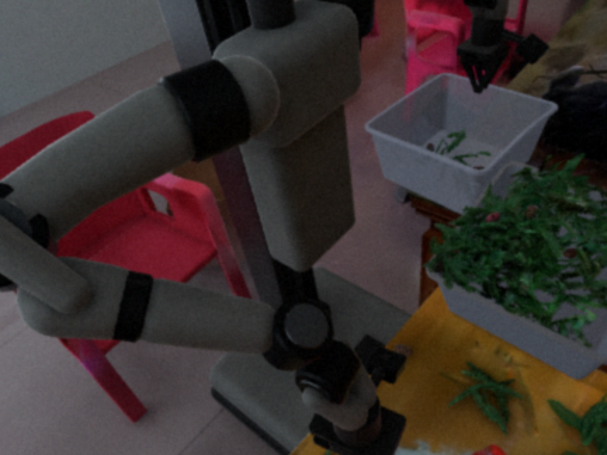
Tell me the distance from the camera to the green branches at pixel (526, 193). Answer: Measured from the camera, the green branches at pixel (526, 193) are 72.6 centimeters away.
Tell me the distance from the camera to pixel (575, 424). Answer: Measured from the camera, pixel (575, 424) is 71.0 centimeters away.
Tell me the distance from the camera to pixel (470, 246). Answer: Measured from the camera, pixel (470, 246) is 77.9 centimeters away.
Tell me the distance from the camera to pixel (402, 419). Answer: Measured from the camera, pixel (402, 419) is 56.4 centimeters away.
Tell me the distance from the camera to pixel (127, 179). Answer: Measured from the camera, pixel (127, 179) is 44.5 centimeters away.
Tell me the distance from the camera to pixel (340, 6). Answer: Measured from the camera, pixel (340, 6) is 65.8 centimeters away.
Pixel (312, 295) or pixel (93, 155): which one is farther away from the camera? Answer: Of the two, pixel (312, 295) and pixel (93, 155), the farther is pixel (312, 295).
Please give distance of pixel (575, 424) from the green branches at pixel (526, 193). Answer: The real-world distance between pixel (575, 424) and the green branches at pixel (526, 193) is approximately 35.6 centimeters.
